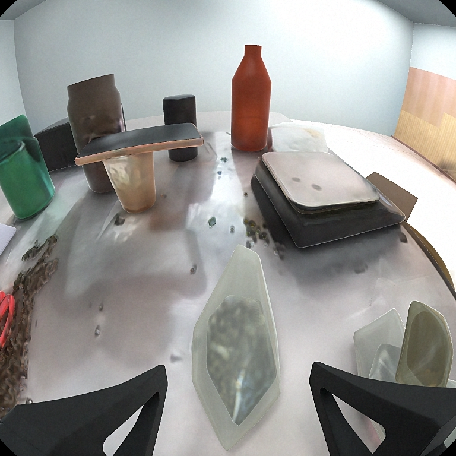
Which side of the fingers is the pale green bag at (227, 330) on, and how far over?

6 millimeters to the left.

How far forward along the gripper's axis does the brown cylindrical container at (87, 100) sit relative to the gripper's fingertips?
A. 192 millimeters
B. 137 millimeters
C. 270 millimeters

B

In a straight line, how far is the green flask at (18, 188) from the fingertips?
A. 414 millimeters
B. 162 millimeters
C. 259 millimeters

A

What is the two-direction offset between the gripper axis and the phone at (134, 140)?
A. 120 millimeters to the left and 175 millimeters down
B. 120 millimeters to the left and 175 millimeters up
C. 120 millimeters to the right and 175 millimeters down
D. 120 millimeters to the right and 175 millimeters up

B

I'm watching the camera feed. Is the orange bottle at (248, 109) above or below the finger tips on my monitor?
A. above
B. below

A

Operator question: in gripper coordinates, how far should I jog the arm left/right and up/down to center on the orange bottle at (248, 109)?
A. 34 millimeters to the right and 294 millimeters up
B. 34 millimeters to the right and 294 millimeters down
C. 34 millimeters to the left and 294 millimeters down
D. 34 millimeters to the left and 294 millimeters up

A

